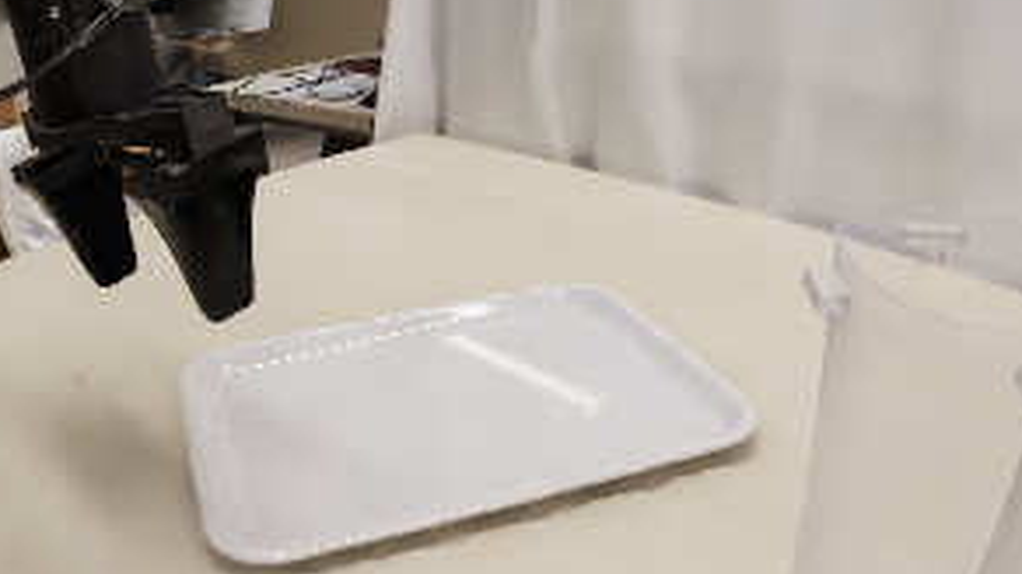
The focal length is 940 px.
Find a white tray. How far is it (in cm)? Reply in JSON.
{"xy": [425, 435], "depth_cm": 44.6}
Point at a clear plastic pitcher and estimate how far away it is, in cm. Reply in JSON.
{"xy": [946, 372], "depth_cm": 17.6}
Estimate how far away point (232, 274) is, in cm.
35.9
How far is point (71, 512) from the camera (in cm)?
39.1
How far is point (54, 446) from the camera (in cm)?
43.9
